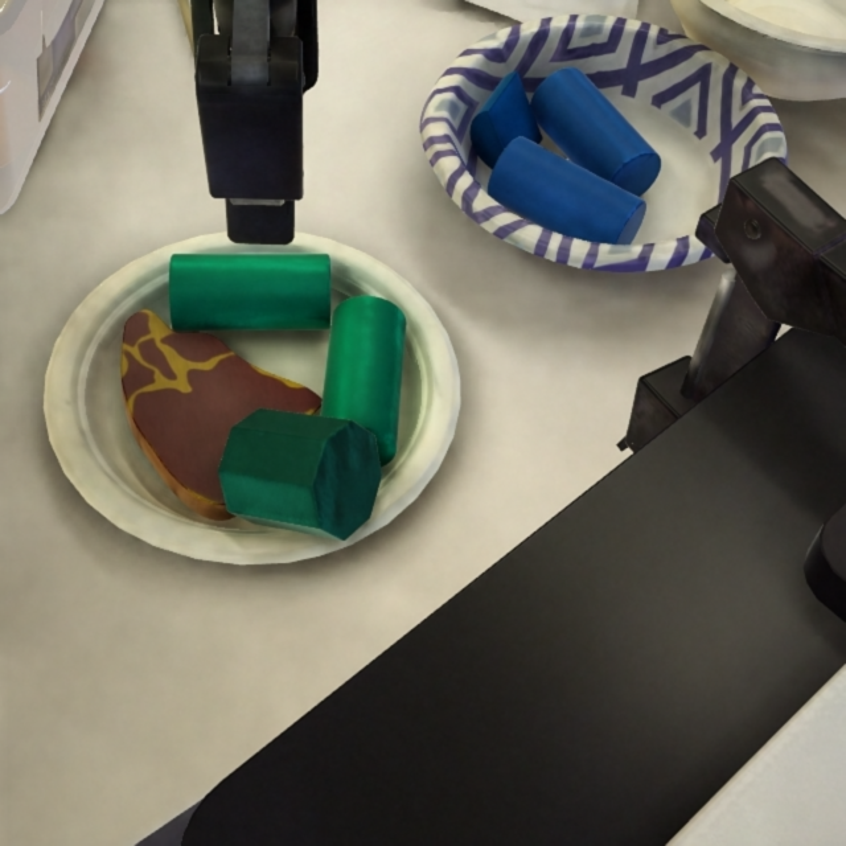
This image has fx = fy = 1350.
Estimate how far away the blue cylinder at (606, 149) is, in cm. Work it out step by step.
Real size ≈ 6.5 cm
Edge pixels: (543, 80), (645, 191)
Size in the image = √((645 − 543)² + (191 − 80)²) = 151 px
Distance from the camera = focal length × real size ÷ size in the image = 1350 × 6.5 ÷ 151 = 58.1 cm
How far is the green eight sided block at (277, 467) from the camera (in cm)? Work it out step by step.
Real size ≈ 5.4 cm
Edge pixels: (222, 457), (379, 486)
Size in the image = √((379 − 222)² + (486 − 457)²) = 160 px
Distance from the camera = focal length × real size ÷ size in the image = 1350 × 5.4 ÷ 160 = 45.6 cm
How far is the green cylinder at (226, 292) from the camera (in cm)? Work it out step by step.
Real size ≈ 5.9 cm
Edge pixels: (169, 292), (330, 292)
Size in the image = 330 − 169 = 161 px
Distance from the camera = focal length × real size ÷ size in the image = 1350 × 5.9 ÷ 161 = 49.5 cm
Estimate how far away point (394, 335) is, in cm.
49.9
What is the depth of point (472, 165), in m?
0.58
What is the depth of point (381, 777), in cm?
27.8
